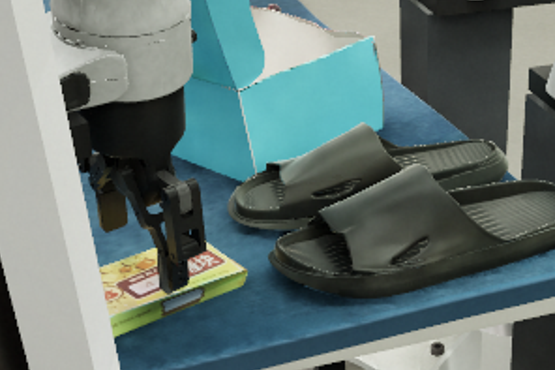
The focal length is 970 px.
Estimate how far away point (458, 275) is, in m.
0.793
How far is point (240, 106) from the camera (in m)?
0.908
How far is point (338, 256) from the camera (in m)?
0.807
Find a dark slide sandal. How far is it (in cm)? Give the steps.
Position in the image: (377, 250)
Endpoints: (407, 167), (439, 283)
Span in the image = √((439 - 407)² + (283 - 167)²) = 120 px
Physical span ≈ 10.5 cm
Distance = focal length × physical span / span in the image = 970 × 10.5 / 120 = 84.9 cm
